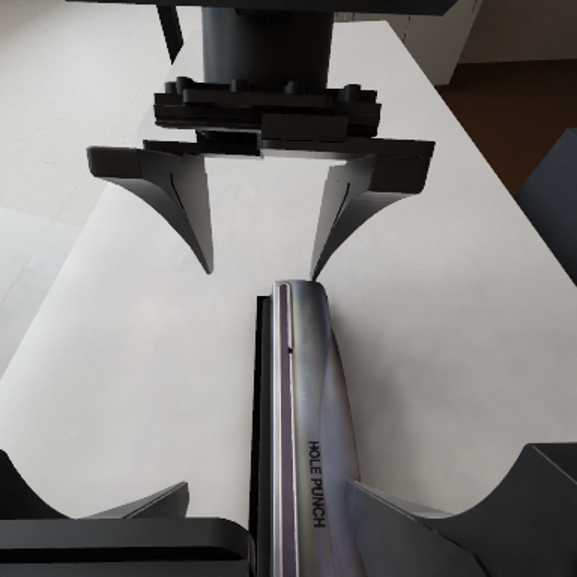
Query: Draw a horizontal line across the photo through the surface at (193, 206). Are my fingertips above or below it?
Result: In the photo, the fingertips are below the surface at (193, 206).
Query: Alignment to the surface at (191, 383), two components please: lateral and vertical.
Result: That's 54 millimeters to the left and 3 millimeters up.
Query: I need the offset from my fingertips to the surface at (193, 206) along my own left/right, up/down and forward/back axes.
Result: It needs 42 millimeters to the left, 128 millimeters up and 68 millimeters forward.
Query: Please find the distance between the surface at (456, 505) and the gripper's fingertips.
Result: Distance is 115 millimeters.
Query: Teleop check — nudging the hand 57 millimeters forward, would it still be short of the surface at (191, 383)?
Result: yes
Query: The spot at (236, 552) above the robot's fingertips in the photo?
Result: No.
